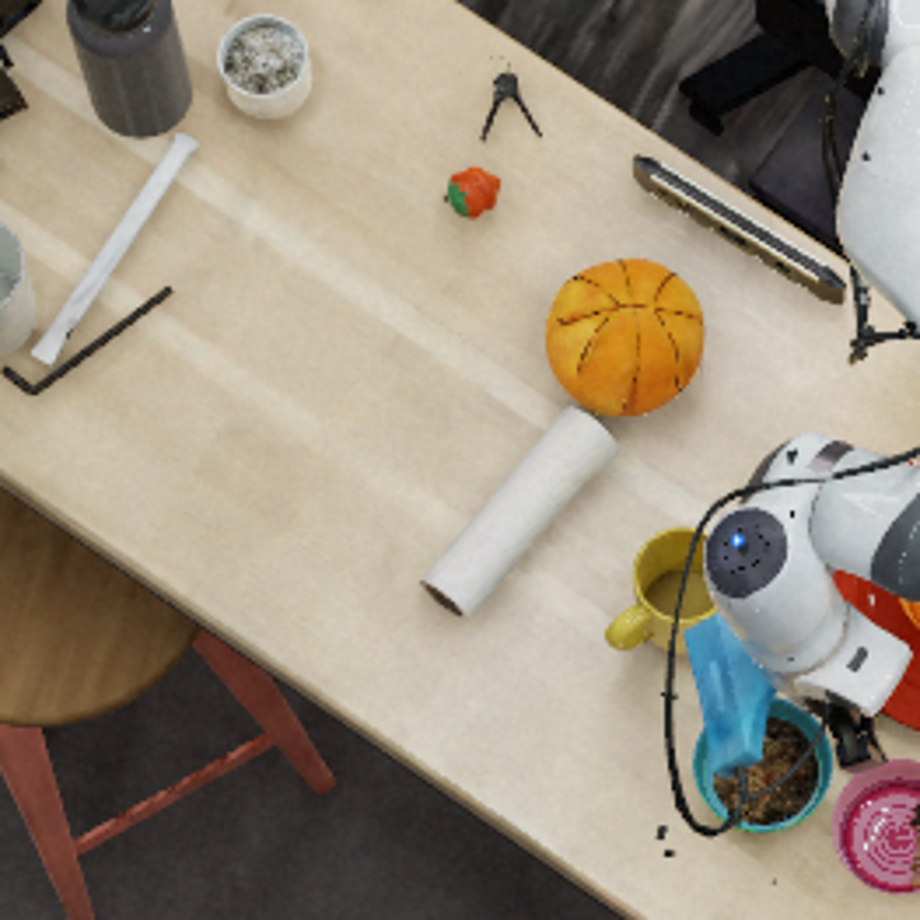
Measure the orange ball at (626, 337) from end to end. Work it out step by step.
Real size ≈ 13.8 cm
Endpoints: (545, 337), (705, 337)
Size in the image = 705 - 545 = 160 px
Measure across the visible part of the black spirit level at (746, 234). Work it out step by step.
Real size ≈ 22.5 cm
Endpoints: (633, 164), (846, 296)
Size in the image = sqrt((846 - 633)^2 + (296 - 164)^2) = 251 px
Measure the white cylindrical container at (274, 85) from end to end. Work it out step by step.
Real size ≈ 9.3 cm
Endpoints: (264, 13), (264, 118)
Size in the image = 118 - 13 = 105 px
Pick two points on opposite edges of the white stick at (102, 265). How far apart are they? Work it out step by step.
Real size ≈ 24.8 cm
Endpoints: (39, 360), (189, 136)
Size in the image = sqrt((189 - 39)^2 + (360 - 136)^2) = 270 px
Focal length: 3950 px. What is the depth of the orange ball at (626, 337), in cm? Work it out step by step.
Depth = focal length * real size / size in the image = 3950 * 13.8 / 160 = 340.7 cm
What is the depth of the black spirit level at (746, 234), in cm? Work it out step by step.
Depth = focal length * real size / size in the image = 3950 * 22.5 / 251 = 354.1 cm
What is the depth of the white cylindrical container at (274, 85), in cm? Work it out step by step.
Depth = focal length * real size / size in the image = 3950 * 9.3 / 105 = 349.9 cm
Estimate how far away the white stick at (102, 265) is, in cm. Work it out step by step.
Depth = focal length * real size / size in the image = 3950 * 24.8 / 270 = 362.8 cm
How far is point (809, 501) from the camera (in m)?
3.054
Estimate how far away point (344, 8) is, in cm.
358.0
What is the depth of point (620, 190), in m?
3.547
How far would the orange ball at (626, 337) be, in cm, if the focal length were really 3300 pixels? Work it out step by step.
Depth = focal length * real size / size in the image = 3300 * 13.8 / 160 = 284.6 cm
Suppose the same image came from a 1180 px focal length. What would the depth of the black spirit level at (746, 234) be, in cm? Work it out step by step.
Depth = focal length * real size / size in the image = 1180 * 22.5 / 251 = 105.8 cm
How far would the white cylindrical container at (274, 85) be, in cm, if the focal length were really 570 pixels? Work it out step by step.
Depth = focal length * real size / size in the image = 570 * 9.3 / 105 = 50.5 cm
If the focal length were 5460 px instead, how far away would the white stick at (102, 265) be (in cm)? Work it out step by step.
Depth = focal length * real size / size in the image = 5460 * 24.8 / 270 = 501.5 cm
